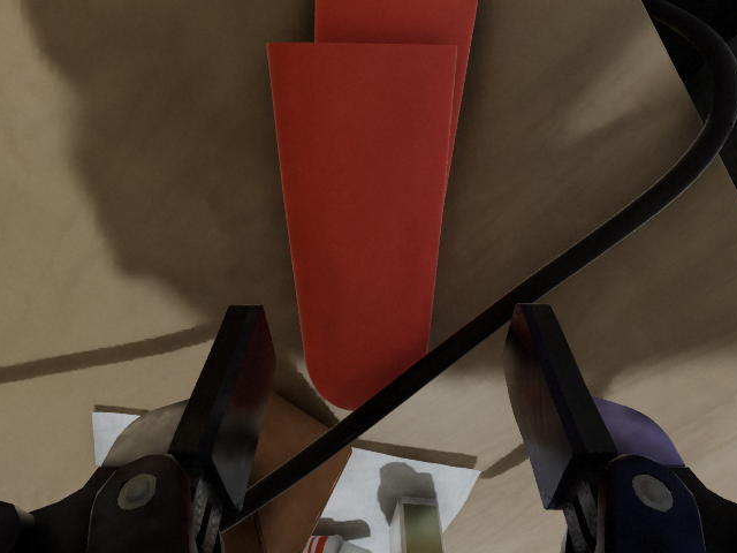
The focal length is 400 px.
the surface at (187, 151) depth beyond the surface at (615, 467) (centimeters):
7.1
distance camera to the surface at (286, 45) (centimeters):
8.0
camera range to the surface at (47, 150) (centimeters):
13.0
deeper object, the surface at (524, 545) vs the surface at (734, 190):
surface at (524, 545)
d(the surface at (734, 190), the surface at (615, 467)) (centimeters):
13.0
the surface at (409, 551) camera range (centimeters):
18.4
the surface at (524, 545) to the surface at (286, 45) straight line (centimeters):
28.0
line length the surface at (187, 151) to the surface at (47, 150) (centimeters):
4.3
